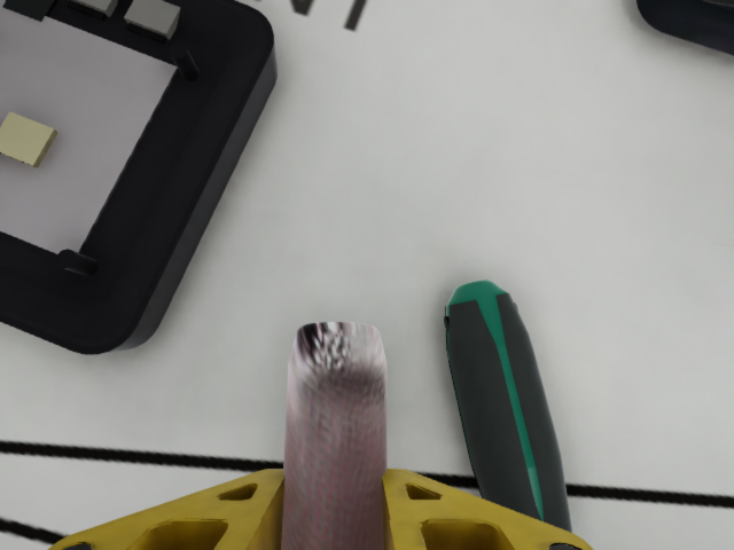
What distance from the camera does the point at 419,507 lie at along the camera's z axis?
0.070m

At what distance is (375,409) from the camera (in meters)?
0.082

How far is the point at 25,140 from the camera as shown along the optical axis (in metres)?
0.130

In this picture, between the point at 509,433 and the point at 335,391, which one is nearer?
the point at 335,391

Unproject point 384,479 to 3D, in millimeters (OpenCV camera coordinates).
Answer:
(3, 35, 80)

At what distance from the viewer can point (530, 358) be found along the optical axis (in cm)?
12.0

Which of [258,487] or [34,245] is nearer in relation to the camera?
[258,487]

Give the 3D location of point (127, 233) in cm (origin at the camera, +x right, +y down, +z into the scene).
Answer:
(-6.7, -1.2, 13.0)

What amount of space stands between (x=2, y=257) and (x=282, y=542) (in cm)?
11.1

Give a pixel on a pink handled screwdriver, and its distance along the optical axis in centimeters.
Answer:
[332, 402], 7.9 centimeters

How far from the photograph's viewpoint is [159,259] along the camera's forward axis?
4.87 inches

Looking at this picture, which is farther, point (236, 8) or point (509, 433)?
point (236, 8)

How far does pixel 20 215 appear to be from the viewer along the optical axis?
12.8 centimetres

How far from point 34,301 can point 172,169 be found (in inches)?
1.99

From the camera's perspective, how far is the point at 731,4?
0.436 feet

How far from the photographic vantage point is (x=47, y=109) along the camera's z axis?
13.4 centimetres

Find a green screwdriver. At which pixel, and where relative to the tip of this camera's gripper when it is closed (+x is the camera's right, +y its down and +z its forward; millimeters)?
[485, 319], offset (37, -31, 30)

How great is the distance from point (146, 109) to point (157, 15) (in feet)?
0.098
